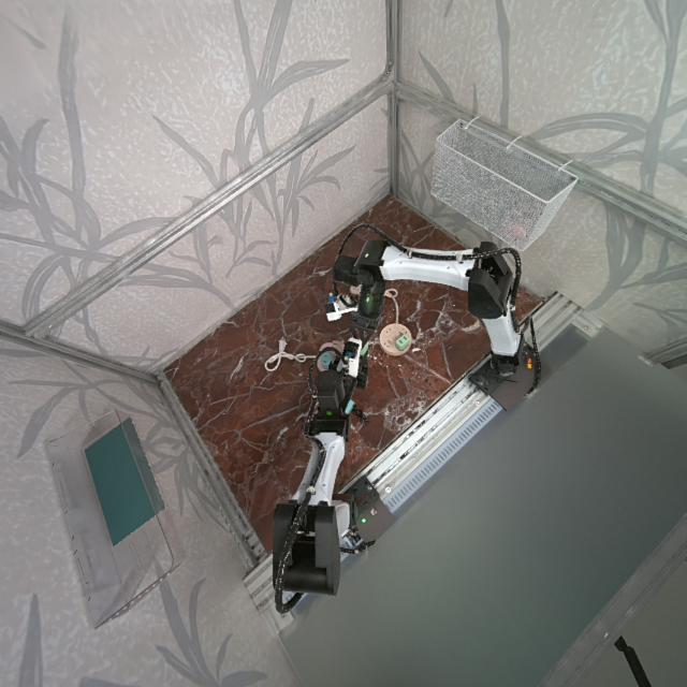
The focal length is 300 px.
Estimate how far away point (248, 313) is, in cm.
109.4
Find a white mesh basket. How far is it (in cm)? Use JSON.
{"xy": [539, 228], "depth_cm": 74.1}
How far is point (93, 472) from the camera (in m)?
0.59
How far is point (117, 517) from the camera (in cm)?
55.1
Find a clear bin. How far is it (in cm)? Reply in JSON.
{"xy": [123, 586], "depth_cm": 51.3}
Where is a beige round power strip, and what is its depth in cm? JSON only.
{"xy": [385, 342], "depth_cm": 94.2}
